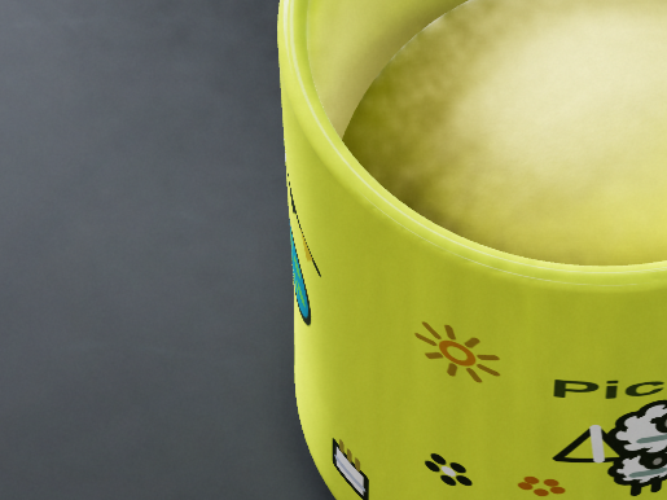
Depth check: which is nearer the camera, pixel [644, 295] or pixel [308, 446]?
Pixel [644, 295] is nearer the lens.

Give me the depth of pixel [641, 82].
Roughly 0.547 m.

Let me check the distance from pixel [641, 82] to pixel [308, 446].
Estimated: 0.092 m.

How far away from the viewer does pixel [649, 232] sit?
0.541 m from the camera.

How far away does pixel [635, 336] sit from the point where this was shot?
Looks like 0.524 m.

